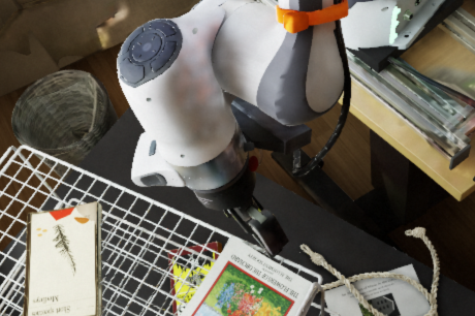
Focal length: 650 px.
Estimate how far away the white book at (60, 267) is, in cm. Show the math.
Physical size ≈ 11.1 cm
Opposite edges: (25, 267), (101, 267)
Apparent size = 101 − 25 = 76 px
Distance from the camera = focal length × physical size ÷ apparent size = 650 × 11.1 ÷ 76 = 94.9 cm
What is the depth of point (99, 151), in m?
1.489
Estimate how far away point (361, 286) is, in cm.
122.6
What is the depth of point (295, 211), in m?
1.330
